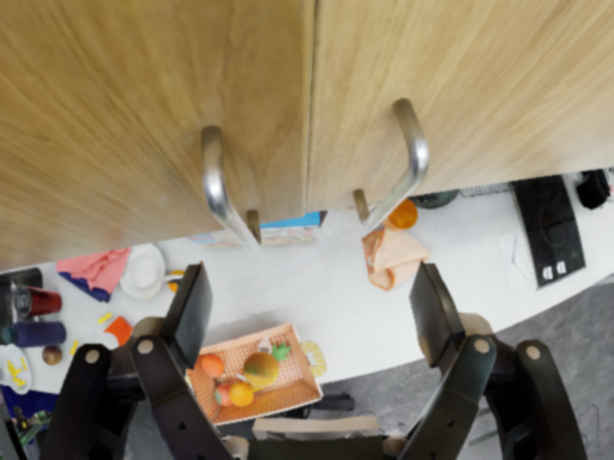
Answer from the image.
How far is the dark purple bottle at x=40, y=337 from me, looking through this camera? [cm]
54.7
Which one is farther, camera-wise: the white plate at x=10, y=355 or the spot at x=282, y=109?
white plate at x=10, y=355
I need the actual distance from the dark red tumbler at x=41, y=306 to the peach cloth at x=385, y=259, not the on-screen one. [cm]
94.9
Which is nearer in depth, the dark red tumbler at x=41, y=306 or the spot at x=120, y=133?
spot at x=120, y=133
